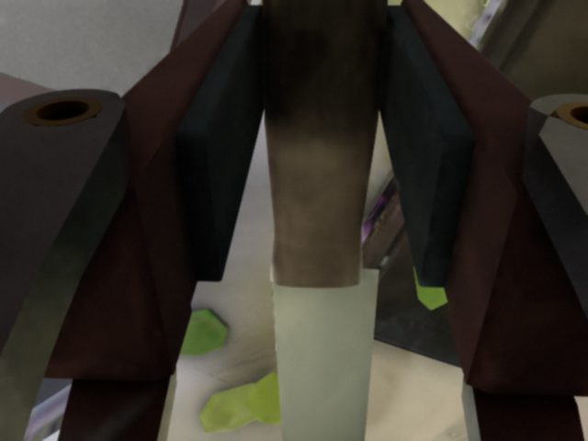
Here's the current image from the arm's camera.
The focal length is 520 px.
Q: How far away does the knife at pixel 311,89 sit from the point where this was shot? Report lengths in cm. No need to be exact.
A: 10 cm.
Q: How far is it from the spot at 408,207 over to the knife at pixel 311,89? Report lengths in cm. No need to be exact.
A: 4 cm.
Q: Which is closer: the spot at 78,243, the spot at 236,57?
A: The spot at 78,243.
Q: Which is nearer to us in this shot, the spot at 527,24 or the spot at 413,116?
A: The spot at 413,116.
Q: farther from camera: the spot at 408,207 than the spot at 390,24? Answer yes or no.
A: No.
Q: Depth of the spot at 282,183 from the viewer? Report lengths in cm. No need to be exact.
A: 11 cm.
